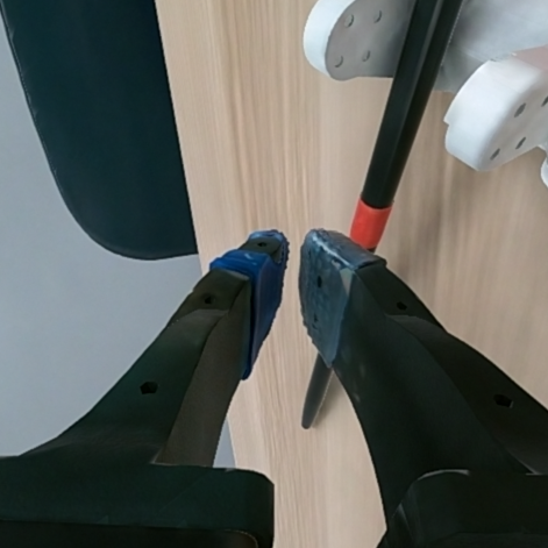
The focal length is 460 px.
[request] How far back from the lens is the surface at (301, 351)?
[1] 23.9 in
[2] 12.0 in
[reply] 2
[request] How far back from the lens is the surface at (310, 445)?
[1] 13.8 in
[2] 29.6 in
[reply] 1
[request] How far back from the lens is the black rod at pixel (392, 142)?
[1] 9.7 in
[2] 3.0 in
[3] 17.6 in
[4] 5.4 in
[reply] 4
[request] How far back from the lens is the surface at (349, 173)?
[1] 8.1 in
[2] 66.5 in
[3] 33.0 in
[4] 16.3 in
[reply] 1
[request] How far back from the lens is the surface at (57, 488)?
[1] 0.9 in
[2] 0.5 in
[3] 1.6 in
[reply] 3
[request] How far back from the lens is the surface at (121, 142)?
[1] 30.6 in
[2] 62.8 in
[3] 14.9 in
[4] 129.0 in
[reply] 3
